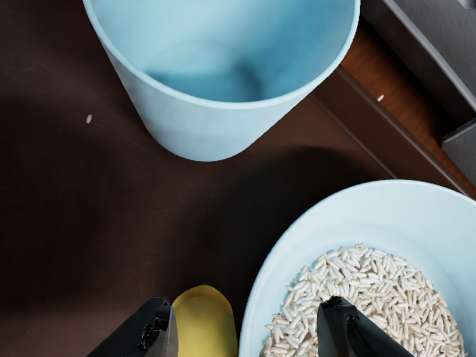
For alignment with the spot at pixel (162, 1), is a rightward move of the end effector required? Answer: No.
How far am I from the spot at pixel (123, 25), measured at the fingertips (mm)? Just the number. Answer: 111
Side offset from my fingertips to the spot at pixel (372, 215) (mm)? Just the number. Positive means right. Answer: +52
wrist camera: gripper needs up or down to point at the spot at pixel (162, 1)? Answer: up
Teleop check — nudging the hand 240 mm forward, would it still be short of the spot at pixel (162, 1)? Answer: No.
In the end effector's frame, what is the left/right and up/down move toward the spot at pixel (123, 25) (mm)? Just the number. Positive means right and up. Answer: (-44, +47)
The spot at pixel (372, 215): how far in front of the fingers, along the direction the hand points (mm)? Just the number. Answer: 88
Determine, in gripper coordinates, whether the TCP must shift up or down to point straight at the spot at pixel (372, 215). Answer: down
